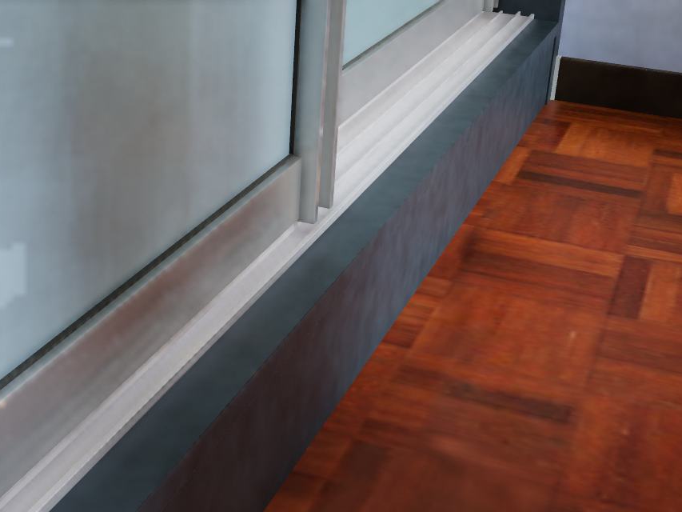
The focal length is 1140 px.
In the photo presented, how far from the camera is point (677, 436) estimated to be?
73.4 centimetres

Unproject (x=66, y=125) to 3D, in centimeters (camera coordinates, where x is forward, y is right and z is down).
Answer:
(45.1, -10.9, -5.2)

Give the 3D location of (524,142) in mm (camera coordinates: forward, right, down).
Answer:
(1280, 206, -128)

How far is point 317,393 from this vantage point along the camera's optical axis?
2.262 ft

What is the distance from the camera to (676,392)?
0.79 m

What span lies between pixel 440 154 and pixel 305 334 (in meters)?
0.30

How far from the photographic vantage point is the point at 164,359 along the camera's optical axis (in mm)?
566

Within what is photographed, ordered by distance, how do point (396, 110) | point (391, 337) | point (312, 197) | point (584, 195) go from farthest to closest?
1. point (584, 195)
2. point (396, 110)
3. point (391, 337)
4. point (312, 197)

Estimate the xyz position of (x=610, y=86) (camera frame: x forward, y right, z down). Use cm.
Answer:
(141.9, 33.4, -21.0)

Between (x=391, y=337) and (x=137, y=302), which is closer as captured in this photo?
(x=137, y=302)

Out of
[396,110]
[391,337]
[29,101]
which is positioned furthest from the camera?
[396,110]

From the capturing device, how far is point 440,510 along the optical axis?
2.112ft

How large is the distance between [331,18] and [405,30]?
364mm

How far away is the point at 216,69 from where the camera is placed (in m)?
0.58

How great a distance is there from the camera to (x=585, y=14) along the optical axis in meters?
1.41

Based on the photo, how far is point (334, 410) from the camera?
2.409 ft

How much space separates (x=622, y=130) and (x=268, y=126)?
0.78 m

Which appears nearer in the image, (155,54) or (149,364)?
(155,54)

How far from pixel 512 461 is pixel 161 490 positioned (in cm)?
28.2

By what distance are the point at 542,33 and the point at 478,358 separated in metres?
0.62

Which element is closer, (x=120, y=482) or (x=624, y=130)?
(x=120, y=482)

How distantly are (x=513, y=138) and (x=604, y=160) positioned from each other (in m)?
0.10

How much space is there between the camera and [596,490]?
67.2 centimetres
